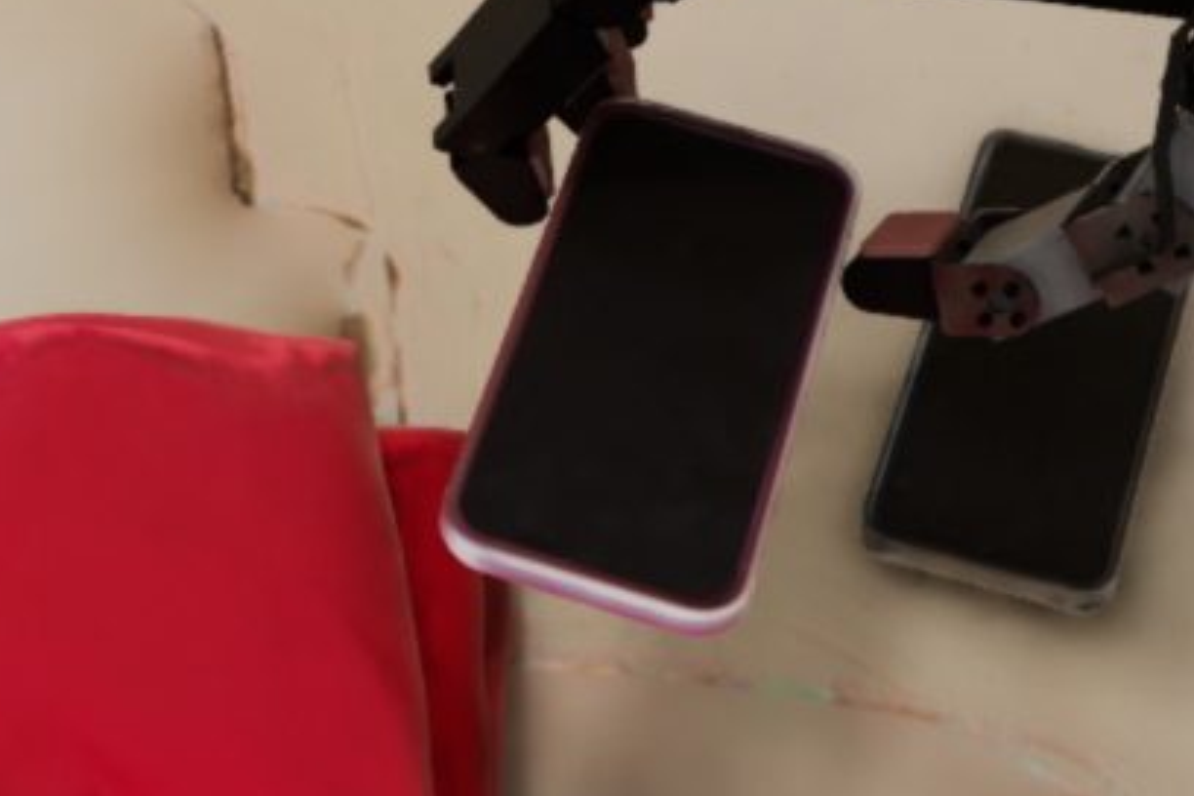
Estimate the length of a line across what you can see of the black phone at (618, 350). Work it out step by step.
Real size ≈ 7.5 cm
Edges: (512, 318), (804, 408)
Size in the image = √((804 - 512)² + (408 - 318)²) = 306 px
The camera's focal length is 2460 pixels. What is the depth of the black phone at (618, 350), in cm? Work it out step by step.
Depth = focal length × real size / size in the image = 2460 × 7.5 / 306 = 60.3 cm
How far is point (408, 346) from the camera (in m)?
0.86
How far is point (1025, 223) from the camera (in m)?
0.62
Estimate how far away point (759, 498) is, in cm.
58.8
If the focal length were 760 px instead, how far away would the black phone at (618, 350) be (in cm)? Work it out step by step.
Depth = focal length × real size / size in the image = 760 × 7.5 / 306 = 18.6 cm
